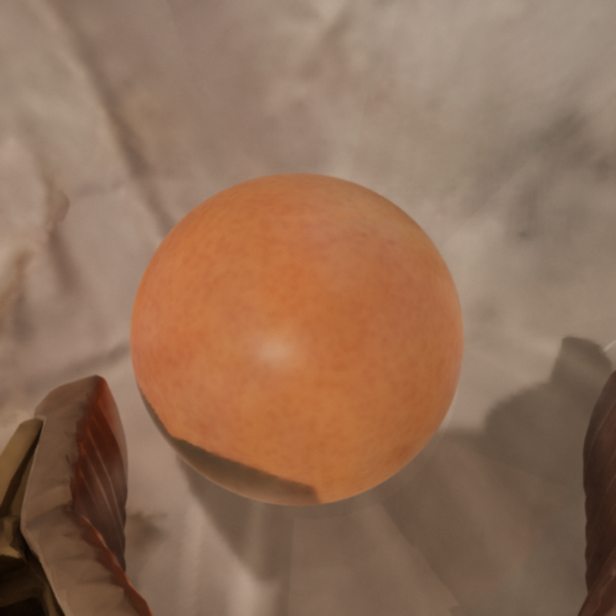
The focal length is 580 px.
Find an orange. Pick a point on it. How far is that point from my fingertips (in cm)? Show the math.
Where the fingertips would meet: pixel (352, 382), depth ≈ 14.7 cm
Orange: pixel (320, 318), depth ≈ 11.5 cm
Forward = object depth − fingertip depth = 11.5 − 14.7 = -3.2 cm
Right of the fingertips ≈ -0.9 cm
Down from the fingertips ≈ -1.7 cm
Total distance = √(forward² + right² + down²) = √((-3.2)² + (-0.9)² + (-1.7)²) = 3.7 cm
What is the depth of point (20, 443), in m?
0.110
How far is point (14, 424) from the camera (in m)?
0.171
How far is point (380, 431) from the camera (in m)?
0.123
